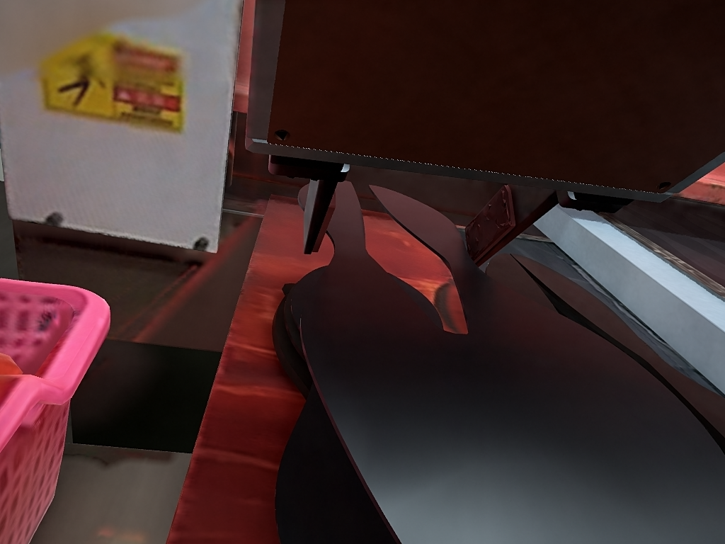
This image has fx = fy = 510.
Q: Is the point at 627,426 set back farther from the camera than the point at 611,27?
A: Yes.
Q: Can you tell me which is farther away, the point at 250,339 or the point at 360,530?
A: The point at 250,339.
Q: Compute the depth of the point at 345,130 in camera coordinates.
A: 5.6 inches.
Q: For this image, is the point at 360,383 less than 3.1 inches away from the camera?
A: No.
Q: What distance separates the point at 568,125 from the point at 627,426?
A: 3.4 inches.
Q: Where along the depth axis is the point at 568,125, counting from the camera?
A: 5.7 inches.
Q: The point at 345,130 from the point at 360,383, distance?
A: 2.8 inches.
